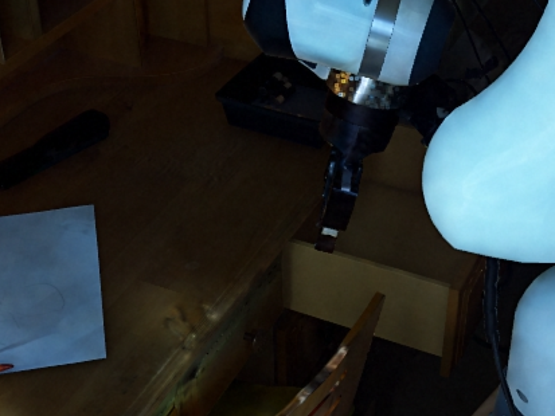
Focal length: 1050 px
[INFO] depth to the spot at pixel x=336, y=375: 104.0 cm
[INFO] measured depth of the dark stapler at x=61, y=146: 139.4 cm
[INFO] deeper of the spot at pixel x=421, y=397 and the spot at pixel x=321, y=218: the spot at pixel x=421, y=397
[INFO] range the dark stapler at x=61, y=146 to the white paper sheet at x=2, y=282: 25.7 cm
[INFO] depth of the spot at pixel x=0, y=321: 114.5 cm
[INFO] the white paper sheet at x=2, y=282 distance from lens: 119.9 cm
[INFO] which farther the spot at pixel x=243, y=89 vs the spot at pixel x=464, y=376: the spot at pixel x=464, y=376
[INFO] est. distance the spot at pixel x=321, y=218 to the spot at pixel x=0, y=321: 37.1 cm
